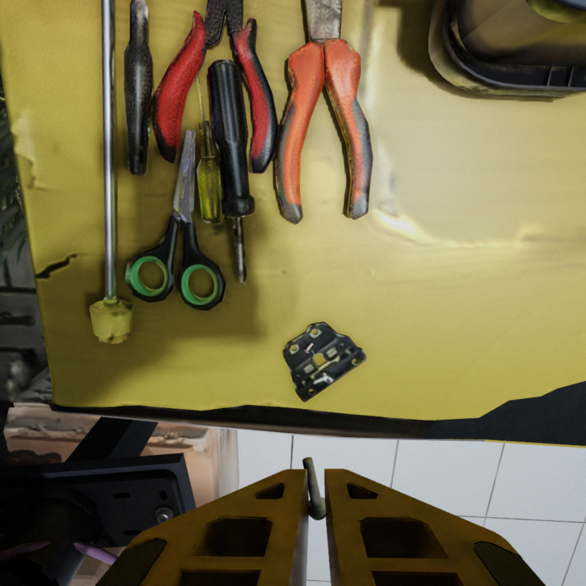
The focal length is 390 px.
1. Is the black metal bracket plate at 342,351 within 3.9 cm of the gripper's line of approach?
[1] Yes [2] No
[2]
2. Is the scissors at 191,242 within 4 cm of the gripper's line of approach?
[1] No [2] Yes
[1]
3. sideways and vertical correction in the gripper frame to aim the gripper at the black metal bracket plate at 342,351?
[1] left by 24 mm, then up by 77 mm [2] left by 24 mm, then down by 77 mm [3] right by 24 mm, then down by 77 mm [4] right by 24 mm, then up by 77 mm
[3]
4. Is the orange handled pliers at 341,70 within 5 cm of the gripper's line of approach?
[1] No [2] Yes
[1]
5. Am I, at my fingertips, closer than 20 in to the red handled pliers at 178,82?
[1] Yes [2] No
[1]
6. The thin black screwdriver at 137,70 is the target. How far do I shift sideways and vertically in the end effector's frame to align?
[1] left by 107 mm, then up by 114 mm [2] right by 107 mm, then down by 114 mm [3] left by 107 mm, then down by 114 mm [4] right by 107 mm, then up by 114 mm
[1]
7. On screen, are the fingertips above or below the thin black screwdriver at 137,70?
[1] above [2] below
[2]
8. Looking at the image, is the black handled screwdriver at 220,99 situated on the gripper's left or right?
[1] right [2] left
[2]
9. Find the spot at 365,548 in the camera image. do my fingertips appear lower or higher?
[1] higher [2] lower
[1]
